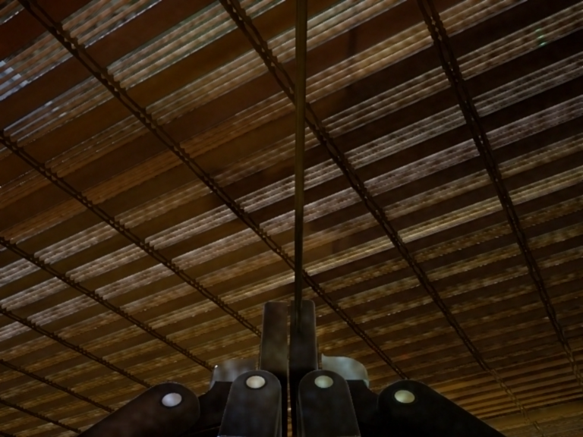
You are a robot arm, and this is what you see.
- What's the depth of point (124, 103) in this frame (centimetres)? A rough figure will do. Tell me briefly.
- The camera is 19 centimetres from point (124, 103).
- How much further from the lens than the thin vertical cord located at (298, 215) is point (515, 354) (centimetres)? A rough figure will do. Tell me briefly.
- About 23 centimetres further away.
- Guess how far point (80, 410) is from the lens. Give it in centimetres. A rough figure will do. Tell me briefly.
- About 40 centimetres.
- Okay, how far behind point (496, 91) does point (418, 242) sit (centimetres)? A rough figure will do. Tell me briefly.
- Roughly 7 centimetres farther from the camera.
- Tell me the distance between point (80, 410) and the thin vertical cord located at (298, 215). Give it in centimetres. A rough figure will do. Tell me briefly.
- Looks like 35 centimetres.
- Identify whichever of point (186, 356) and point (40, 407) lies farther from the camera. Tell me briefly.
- My answer is point (40, 407).
